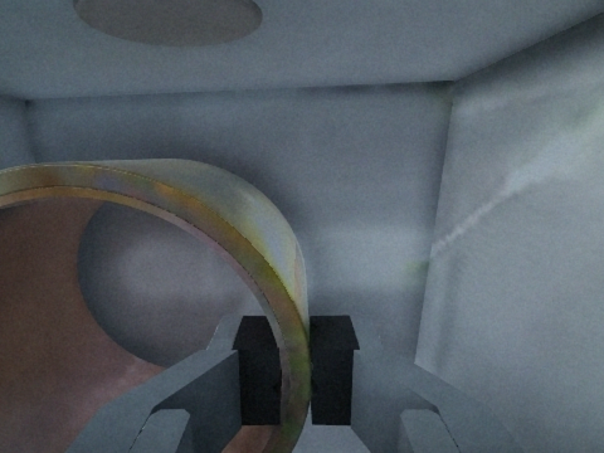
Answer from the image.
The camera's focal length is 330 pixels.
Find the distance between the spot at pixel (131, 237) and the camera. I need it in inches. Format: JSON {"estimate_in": 4.8}
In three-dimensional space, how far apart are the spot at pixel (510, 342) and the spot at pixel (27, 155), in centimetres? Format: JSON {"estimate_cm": 15.7}
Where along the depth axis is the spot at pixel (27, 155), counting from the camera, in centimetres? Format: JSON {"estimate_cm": 11.3}
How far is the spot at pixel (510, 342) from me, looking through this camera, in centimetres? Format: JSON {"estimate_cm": 7.8}
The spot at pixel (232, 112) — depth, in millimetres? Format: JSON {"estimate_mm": 114}
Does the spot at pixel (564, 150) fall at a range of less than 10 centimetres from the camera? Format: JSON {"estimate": true}
